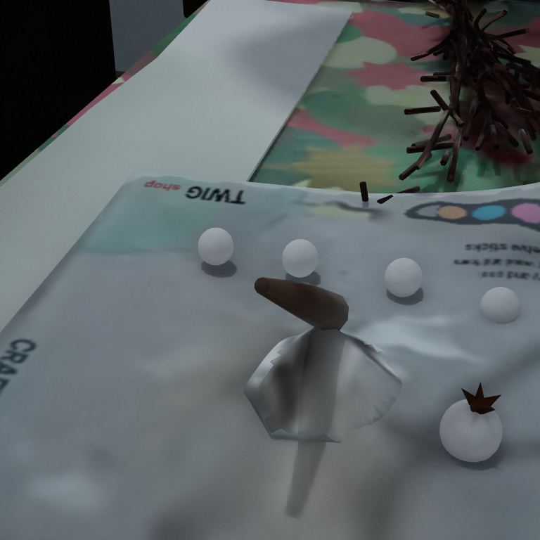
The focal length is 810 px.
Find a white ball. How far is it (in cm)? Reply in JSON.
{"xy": [482, 430], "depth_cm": 15.8}
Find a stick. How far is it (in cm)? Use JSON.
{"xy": [318, 315], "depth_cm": 16.5}
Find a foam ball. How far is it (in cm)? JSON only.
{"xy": [399, 277], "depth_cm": 20.7}
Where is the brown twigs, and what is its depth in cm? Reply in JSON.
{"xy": [513, 93], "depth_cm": 31.1}
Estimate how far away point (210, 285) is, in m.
0.215
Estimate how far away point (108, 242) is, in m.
0.232
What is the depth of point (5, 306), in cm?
20.9
